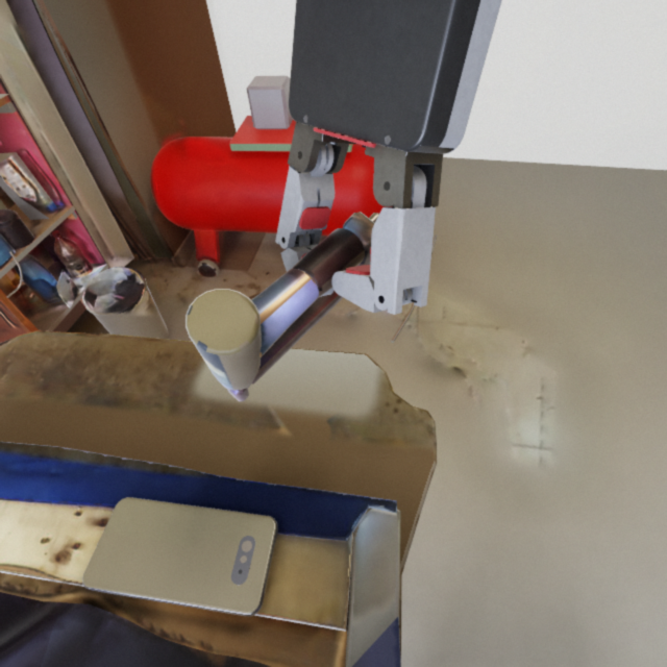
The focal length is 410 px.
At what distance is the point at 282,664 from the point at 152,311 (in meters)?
1.741

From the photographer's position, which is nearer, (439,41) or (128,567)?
(439,41)

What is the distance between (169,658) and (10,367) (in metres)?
0.770

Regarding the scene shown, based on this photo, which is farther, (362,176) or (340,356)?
(362,176)

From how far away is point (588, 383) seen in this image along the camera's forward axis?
68.57 inches

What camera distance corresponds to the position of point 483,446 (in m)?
1.580

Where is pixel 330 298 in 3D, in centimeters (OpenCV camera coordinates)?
(-0.3, -3.7, 42.8)

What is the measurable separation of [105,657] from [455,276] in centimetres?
214.3

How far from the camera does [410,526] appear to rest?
0.616 metres

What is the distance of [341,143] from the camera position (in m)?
0.330

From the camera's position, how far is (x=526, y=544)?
1.351m

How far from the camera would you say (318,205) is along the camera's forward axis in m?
0.357

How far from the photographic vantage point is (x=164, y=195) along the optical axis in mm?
1979

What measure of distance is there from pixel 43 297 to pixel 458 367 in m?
1.828

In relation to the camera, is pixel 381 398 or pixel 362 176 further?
pixel 362 176

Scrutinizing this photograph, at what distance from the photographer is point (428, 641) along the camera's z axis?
1.198 meters

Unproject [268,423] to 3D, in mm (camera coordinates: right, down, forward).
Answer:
(-119, 164, 739)
